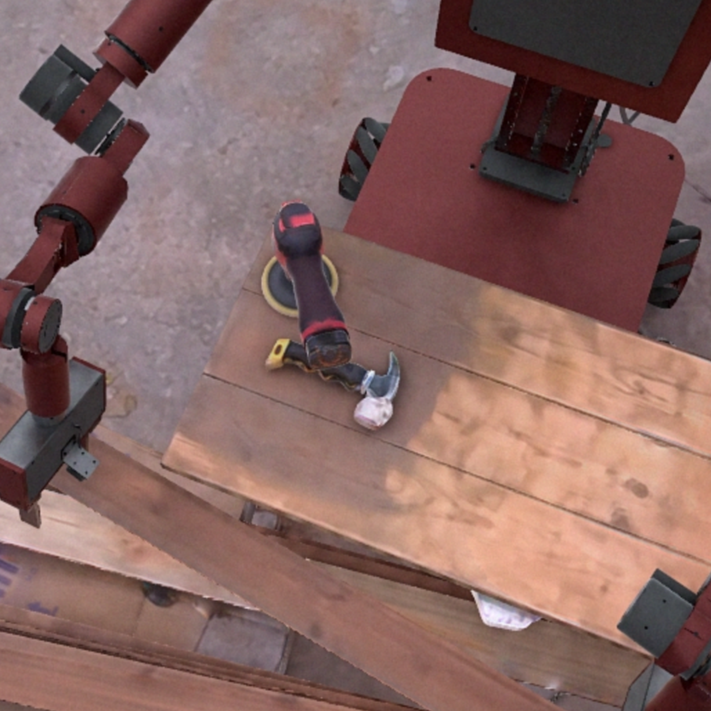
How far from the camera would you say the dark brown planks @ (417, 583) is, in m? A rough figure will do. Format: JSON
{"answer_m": 1.4}

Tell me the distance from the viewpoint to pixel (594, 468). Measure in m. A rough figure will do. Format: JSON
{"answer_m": 1.2}

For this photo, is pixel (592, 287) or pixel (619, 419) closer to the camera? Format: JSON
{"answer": "pixel (619, 419)"}

